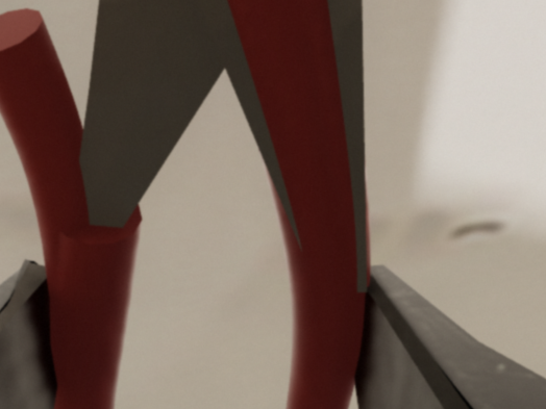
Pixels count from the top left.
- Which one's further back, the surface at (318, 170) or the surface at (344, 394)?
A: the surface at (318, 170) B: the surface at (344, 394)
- B
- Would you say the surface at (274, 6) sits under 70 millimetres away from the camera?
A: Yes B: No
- B
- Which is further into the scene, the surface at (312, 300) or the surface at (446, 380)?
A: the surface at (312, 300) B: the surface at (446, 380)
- A
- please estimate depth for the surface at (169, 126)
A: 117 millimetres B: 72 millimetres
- A
